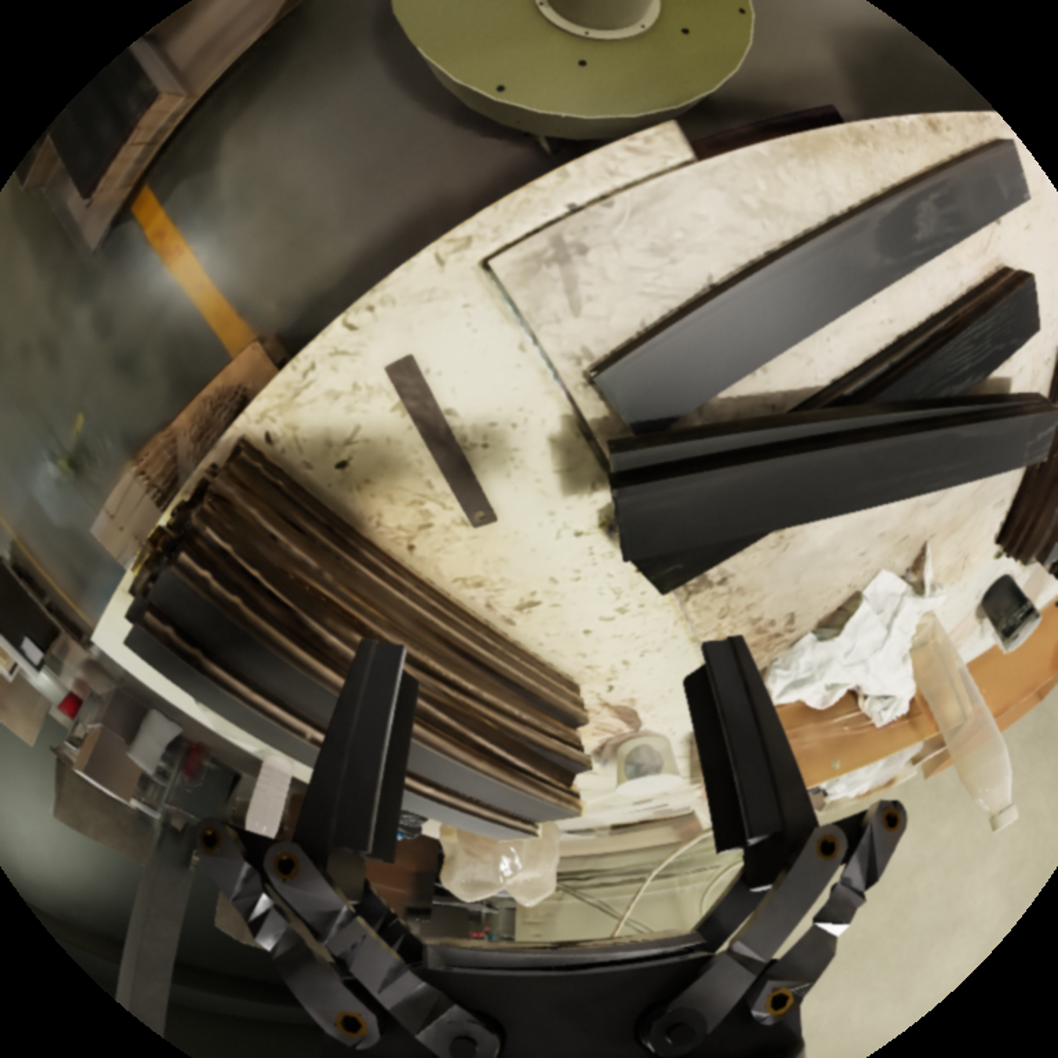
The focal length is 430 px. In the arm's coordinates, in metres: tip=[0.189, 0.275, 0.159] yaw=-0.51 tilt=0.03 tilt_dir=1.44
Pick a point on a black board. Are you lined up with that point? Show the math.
Black board: at (762, 500)
Going straight down, the gripper lands at: (544, 407)
Error right in the picture ~ 0.113 m
Error up in the picture ~ -0.014 m
Picture right, in the arm's axes = (cos(yaw), sin(yaw)) = (cos(-0.51), sin(-0.51)) = (0.873, -0.488)
Picture up, in the arm's axes = (-sin(yaw), cos(yaw)) = (0.488, 0.873)
Move = error right * picture right + error up * picture up = 0.113 * (0.873, -0.488) + (-0.014) * (0.488, 0.873) = (0.092, -0.067) m
Target = tip + move = (0.189, 0.275) + (0.092, -0.067) = (0.281, 0.208) m
Length of the move = sqrt(0.092**2 + (-0.067)**2) = 0.114 m
Lined up (within 0.02 m)? 0.114 >= 0.02, so no
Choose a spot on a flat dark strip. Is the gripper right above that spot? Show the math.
Flat dark strip: at (422, 407)
Going straight down, the gripper lands at: (544, 407)
Error right in the picture ~ -0.073 m
Error up in the picture ~ 0.004 m
Picture right, in the arm's axes = (cos(yaw), sin(yaw)) = (cos(-0.51), sin(-0.51)) = (0.873, -0.488)
Picture up, in the arm's axes = (-sin(yaw), cos(yaw)) = (0.488, 0.873)
Move = error right * picture right + error up * picture up = -0.073 * (0.873, -0.488) + 0.004 * (0.488, 0.873) = (-0.062, 0.039) m
Target = tip + move = (0.189, 0.275) + (-0.062, 0.039) = (0.127, 0.314) m
Length of the move = sqrt((-0.062)**2 + 0.039**2) = 0.073 m
Lined up (within 0.02 m)? 0.073 >= 0.02, so no
